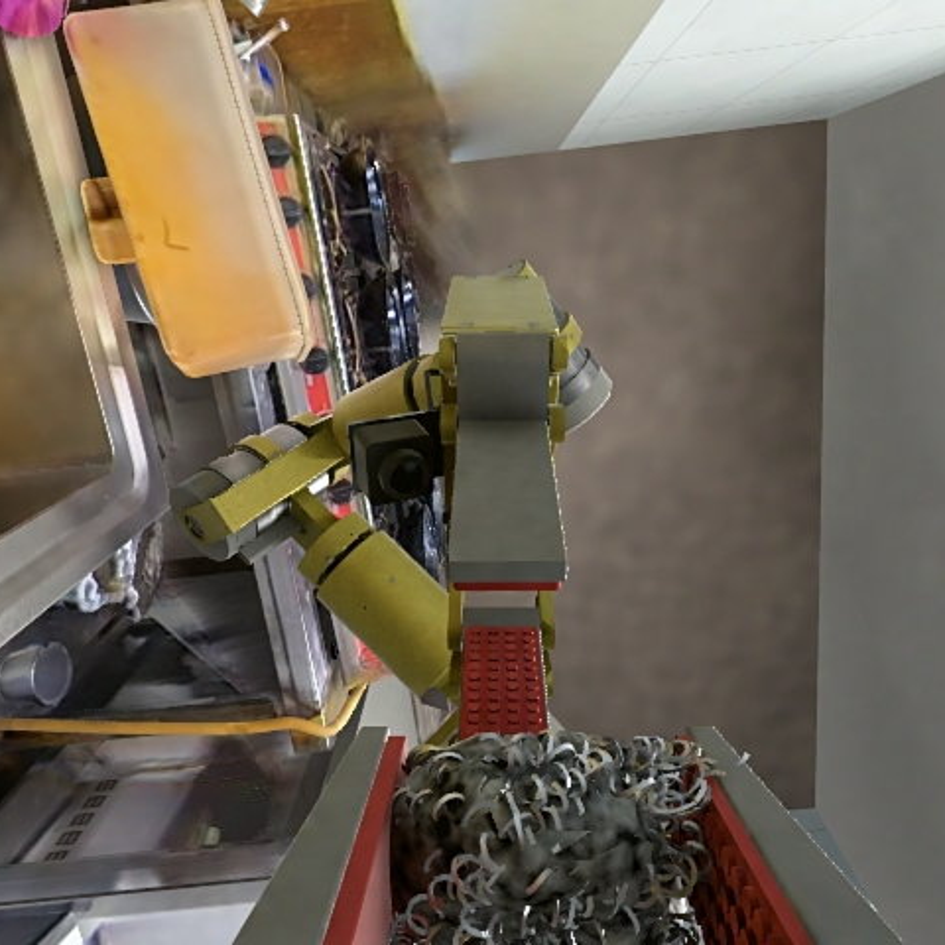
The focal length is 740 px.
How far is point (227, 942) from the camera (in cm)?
115.5
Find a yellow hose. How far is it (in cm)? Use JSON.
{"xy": [239, 727], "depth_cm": 118.8}
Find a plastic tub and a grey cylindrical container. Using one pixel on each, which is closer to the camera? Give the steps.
Plastic tub: pixel (164, 54), depth: about 60.0 cm
Grey cylindrical container: pixel (50, 662), depth: about 141.6 cm
Compare the depths: 60.0 < 141.6
Closer to the camera: plastic tub
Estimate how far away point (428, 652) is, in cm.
60.0
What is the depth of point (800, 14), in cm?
143.7
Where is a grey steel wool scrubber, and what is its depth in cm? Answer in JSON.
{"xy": [465, 833], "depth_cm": 9.7}
